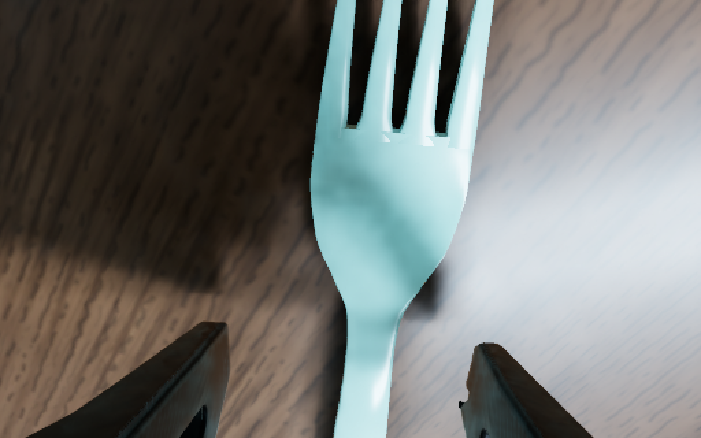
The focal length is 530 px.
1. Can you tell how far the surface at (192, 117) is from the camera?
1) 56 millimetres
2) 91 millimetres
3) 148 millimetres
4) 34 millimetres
2) 91 millimetres
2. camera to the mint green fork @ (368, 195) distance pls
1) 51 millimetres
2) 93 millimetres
2) 93 millimetres
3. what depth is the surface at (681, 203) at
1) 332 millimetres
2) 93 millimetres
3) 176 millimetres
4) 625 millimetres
2) 93 millimetres
